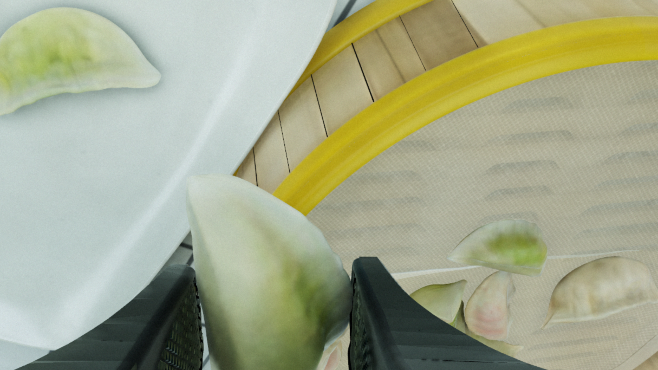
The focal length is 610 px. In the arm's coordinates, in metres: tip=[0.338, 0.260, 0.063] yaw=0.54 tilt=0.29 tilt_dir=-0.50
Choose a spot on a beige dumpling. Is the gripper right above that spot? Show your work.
Beige dumpling: pixel (603, 276)
Spot straight below the gripper: (244, 82)
Error right in the image ≈ 0.160 m
Error up in the image ≈ -0.097 m
Image right, in the arm's axes = (cos(yaw), sin(yaw)) = (cos(0.54), sin(0.54)) = (0.858, 0.514)
Image up, in the arm's axes = (-sin(yaw), cos(yaw)) = (-0.514, 0.858)
Move = error right × image right + error up × image up = 0.160 × (0.858, 0.514) + (-0.097) × (-0.514, 0.858) = (0.187, -0.001) m
Goal = tip + move = (0.338, 0.260) + (0.187, -0.001) = (0.525, 0.259) m
Length of the move = √(0.187² + (-0.001)²) = 0.187 m
Lined up (within 0.02 m)? 0.187 ≥ 0.02, so no
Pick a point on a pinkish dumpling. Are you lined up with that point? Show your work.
Pinkish dumpling: pixel (495, 316)
Spot straight below the gripper: (244, 82)
Error right in the image ≈ 0.107 m
Error up in the image ≈ -0.110 m
Image right, in the arm's axes = (cos(yaw), sin(yaw)) = (cos(0.54), sin(0.54)) = (0.858, 0.514)
Image up, in the arm's axes = (-sin(yaw), cos(yaw)) = (-0.514, 0.858)
Move = error right × image right + error up × image up = 0.107 × (0.858, 0.514) + (-0.110) × (-0.514, 0.858) = (0.148, -0.039) m
Goal = tip + move = (0.338, 0.260) + (0.148, -0.039) = (0.486, 0.221) m
Length of the move = √(0.148² + (-0.039)²) = 0.153 m
Lined up (within 0.02 m)? 0.153 ≥ 0.02, so no
